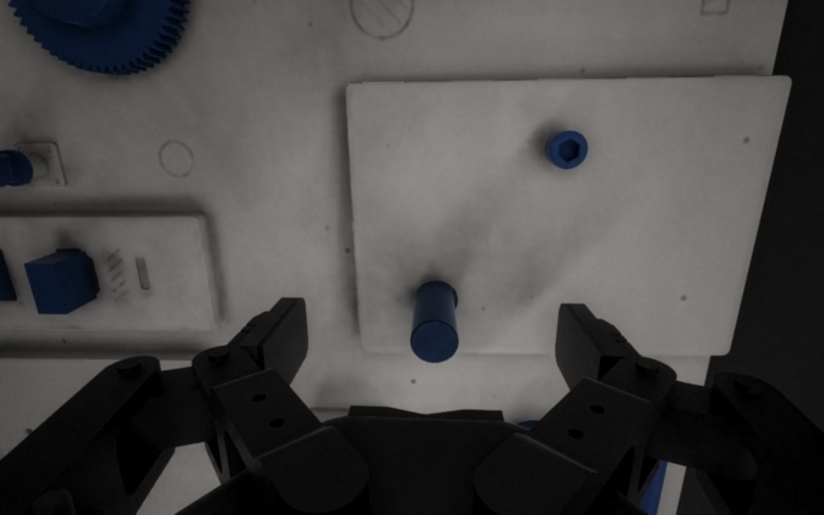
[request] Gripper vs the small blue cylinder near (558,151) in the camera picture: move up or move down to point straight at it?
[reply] up
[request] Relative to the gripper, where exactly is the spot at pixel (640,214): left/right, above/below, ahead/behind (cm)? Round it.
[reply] right by 8 centimeters / up by 3 centimeters / forward by 2 centimeters
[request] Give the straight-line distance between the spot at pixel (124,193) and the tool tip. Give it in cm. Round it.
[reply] 14 centimeters
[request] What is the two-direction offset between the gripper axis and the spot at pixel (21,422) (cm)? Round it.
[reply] left by 20 centimeters / down by 7 centimeters
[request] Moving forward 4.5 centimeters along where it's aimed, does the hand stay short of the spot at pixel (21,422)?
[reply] no
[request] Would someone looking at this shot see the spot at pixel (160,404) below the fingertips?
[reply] yes
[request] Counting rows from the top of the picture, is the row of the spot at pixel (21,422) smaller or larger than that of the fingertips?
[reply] larger
